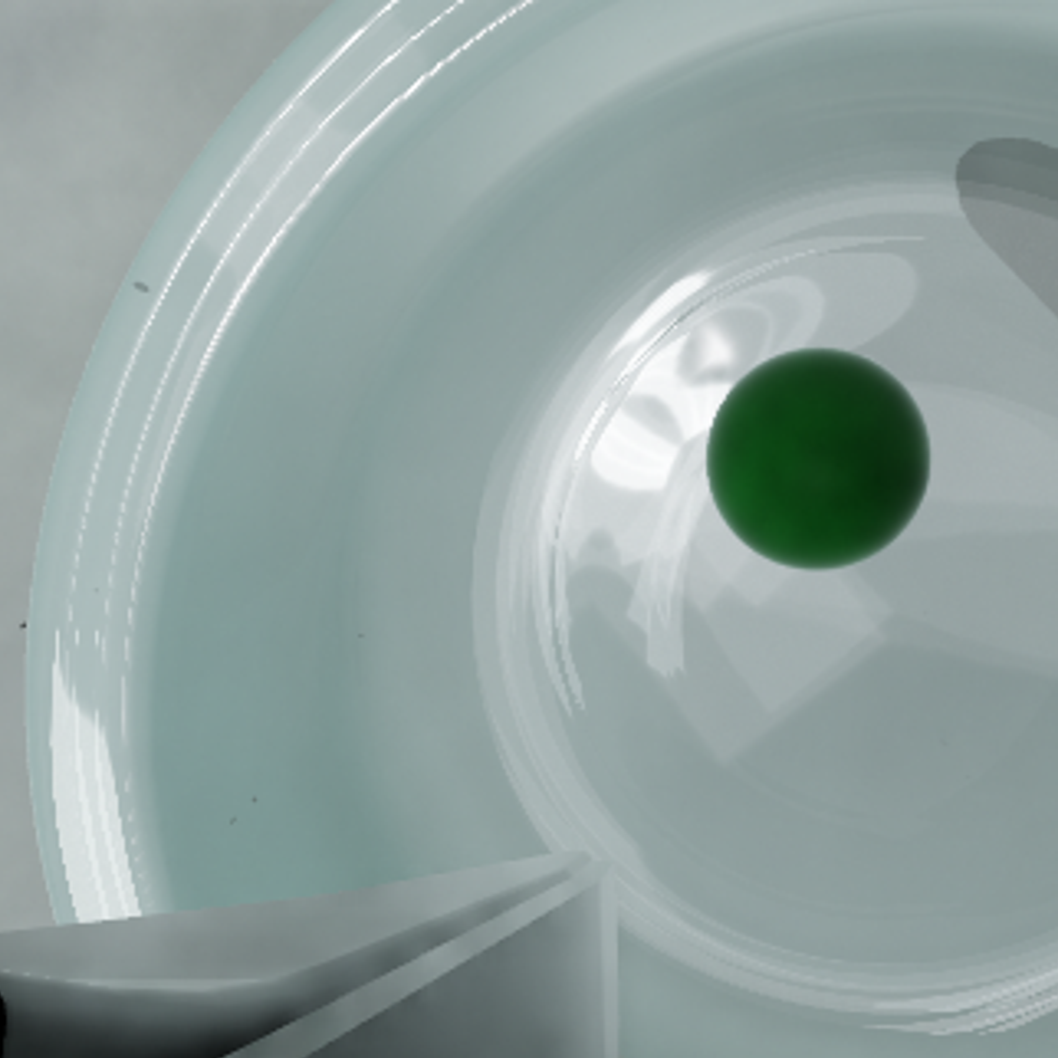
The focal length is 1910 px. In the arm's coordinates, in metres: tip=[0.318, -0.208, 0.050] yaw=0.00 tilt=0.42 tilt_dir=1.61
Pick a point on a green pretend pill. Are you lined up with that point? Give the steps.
Green pretend pill: at (859, 445)
Going straight down, the gripper lands at: (802, 649)
Gap right in the image ≈ 0.003 m
Gap up in the image ≈ 0.018 m
Image right, in the arm's axes = (cos(yaw), sin(yaw)) = (cos(0.00), sin(0.00)) = (1.000, 0.000)
Image up, in the arm's axes = (-sin(yaw), cos(yaw)) = (0.000, 1.000)
Move = gap right × image right + gap up × image up = 0.003 × (1.000, 0.000) + 0.018 × (0.000, 1.000) = (0.003, 0.018) m
Goal = tip + move = (0.318, -0.208) + (0.003, 0.018) = (0.321, -0.190) m
Distance to move = √(0.003² + 0.018²) = 0.018 m
Lined up (within 0.02 m)? 0.018 < 0.02, so yes
